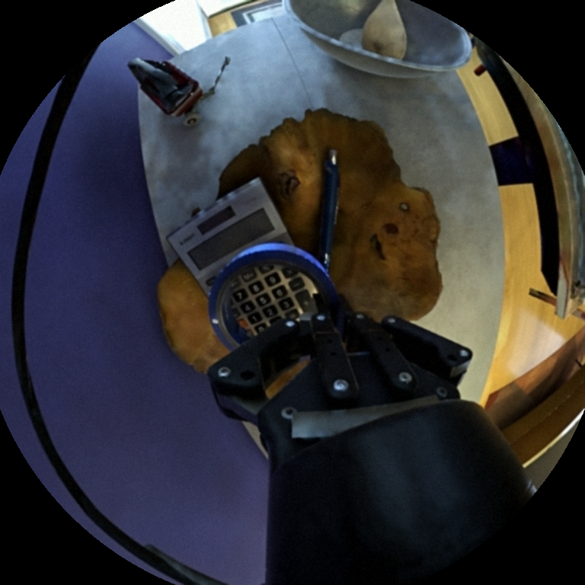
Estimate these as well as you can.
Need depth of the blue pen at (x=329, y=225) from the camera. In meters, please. Around 0.182 m.
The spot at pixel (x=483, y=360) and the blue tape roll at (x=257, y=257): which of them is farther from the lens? The farther one is the spot at pixel (x=483, y=360).
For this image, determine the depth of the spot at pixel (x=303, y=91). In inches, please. 6.5 in from the camera.
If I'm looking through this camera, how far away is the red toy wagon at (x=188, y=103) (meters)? Its depth is about 0.152 m.
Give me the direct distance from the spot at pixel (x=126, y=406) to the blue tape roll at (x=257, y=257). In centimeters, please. 20.1 cm
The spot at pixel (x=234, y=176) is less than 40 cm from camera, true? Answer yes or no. yes
